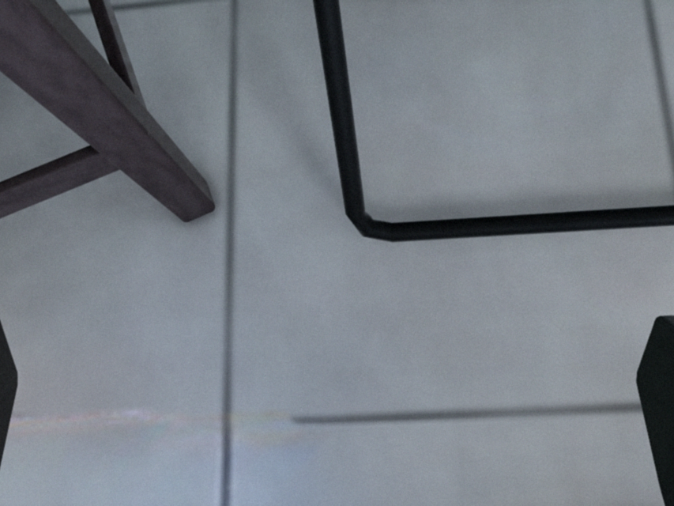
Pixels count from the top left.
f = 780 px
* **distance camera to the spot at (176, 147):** 26.5 in.
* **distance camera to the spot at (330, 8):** 20.6 in.
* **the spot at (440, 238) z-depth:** 27.1 in.
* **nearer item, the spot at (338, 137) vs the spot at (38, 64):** The spot at (38, 64).
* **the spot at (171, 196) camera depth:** 26.8 in.
